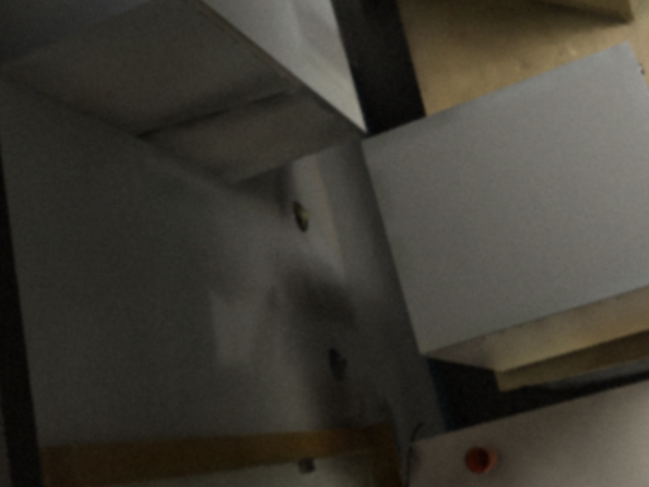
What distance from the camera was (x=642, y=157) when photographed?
151.2 centimetres

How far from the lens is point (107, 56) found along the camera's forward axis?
4.457 feet

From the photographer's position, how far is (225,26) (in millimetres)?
1358

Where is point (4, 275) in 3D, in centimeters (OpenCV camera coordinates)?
(-13.9, 1.3, 42.3)

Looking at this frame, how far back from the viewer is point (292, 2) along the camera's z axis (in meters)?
1.70

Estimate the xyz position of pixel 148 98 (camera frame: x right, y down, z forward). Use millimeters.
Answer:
(-281, -231, 1526)

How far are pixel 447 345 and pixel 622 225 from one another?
33.0 centimetres

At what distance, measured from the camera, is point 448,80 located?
2.37m

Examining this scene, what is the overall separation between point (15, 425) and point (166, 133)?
4.290ft

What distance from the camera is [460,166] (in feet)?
5.30

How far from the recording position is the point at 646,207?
1499mm

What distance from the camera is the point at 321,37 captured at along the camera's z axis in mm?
1822

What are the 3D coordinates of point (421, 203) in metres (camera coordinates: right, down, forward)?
(0.161, -0.069, 1.629)

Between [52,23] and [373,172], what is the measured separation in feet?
2.02

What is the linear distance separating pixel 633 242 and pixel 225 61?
679 millimetres

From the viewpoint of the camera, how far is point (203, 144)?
5.809 feet
